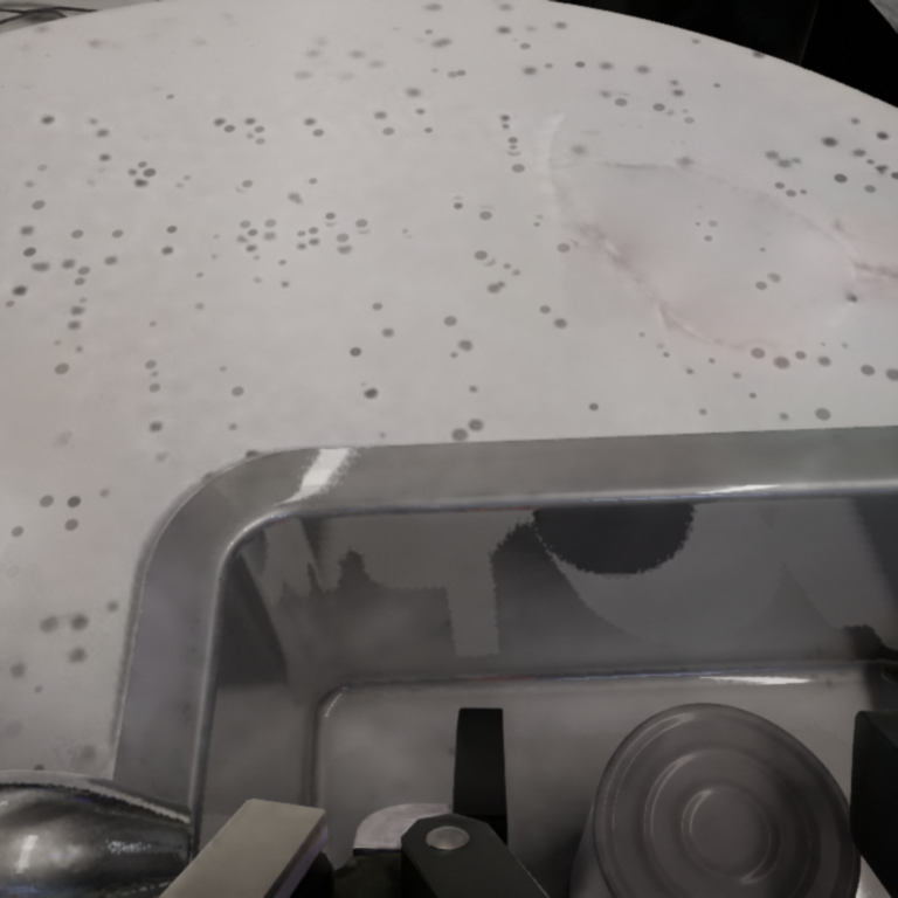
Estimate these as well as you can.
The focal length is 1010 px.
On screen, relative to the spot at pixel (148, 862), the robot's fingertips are higher.
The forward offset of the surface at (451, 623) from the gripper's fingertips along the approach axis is 0.06 m.
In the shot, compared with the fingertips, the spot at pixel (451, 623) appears higher.
